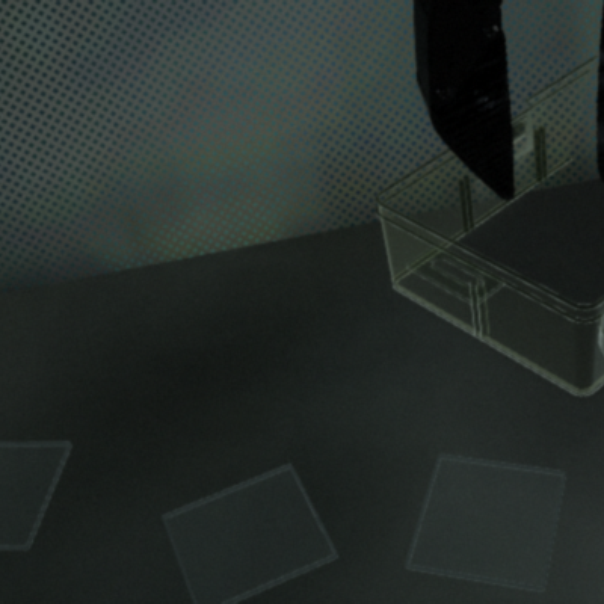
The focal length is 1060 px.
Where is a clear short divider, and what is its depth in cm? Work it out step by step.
Pixel: (502, 511)
Endpoints: (421, 509), (555, 531)
Span in pixels = √((555 - 421)² + (531 - 509)²) = 136 px
Physical span ≈ 4.8 cm
Depth = focal length × physical span / span in pixels = 1060 × 4.8 / 136 = 37.4 cm
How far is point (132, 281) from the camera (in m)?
0.50
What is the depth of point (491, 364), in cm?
43.2
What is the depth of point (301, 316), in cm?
46.7
